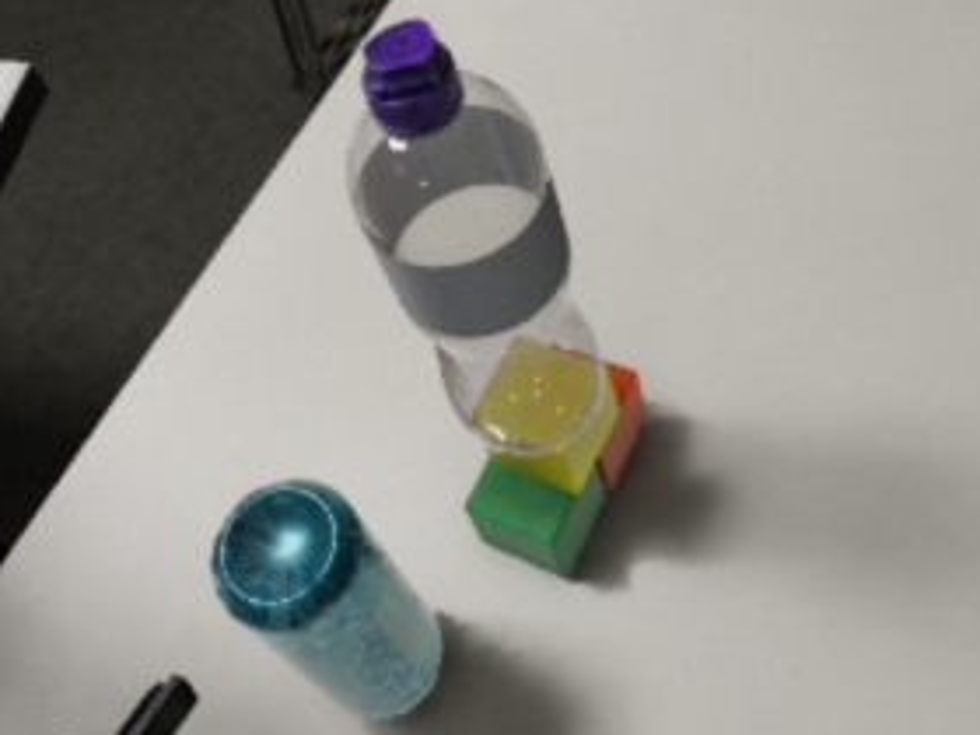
Measure the clear bottle seen at (491,264) to the green block seen at (551,519), straight line. A rough figure will do. Tell me briefly. -> approx 0.21 metres
Estimate the blue can seen at (281,537)'s real width, not how big it looks in the image. A rough figure will do. Tell me briefly. -> Just about 0.06 metres.
what is distance of the green block seen at (551,519) to the camera
A rough figure will do. Answer in a sentence. -> It's 0.62 metres away.
Ranking the clear bottle seen at (491,264) and the blue can seen at (281,537) by distance from the camera, which comes out farther? Answer in a sentence. -> The blue can is more distant.
